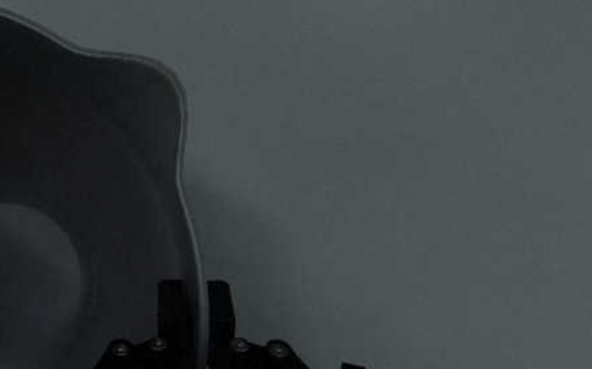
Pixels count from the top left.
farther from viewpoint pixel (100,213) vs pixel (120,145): pixel (100,213)
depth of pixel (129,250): 24.8 cm
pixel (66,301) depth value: 26.8 cm
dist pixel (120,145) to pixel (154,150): 4.2 cm
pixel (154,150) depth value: 17.2 cm
